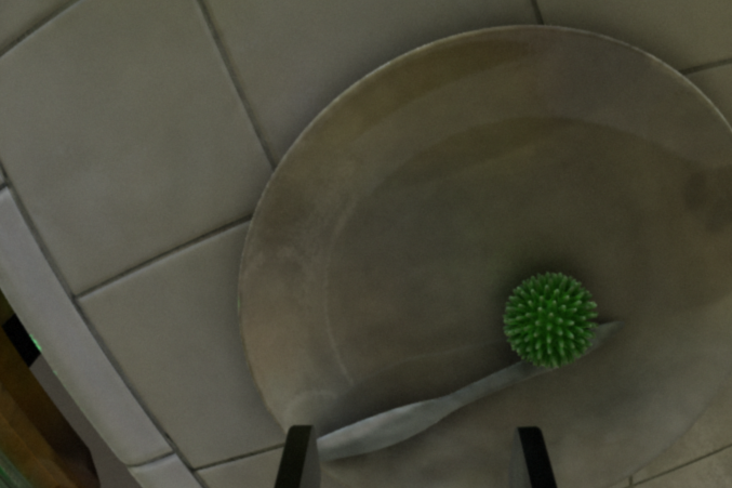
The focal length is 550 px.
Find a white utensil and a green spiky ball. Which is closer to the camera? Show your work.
White utensil: at (410, 418), depth ≈ 22.7 cm
Green spiky ball: at (559, 312), depth ≈ 19.6 cm
Compare the depths: 19.6 < 22.7
Closer: green spiky ball
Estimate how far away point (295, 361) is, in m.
0.217
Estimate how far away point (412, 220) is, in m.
0.205
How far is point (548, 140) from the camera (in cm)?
19.0
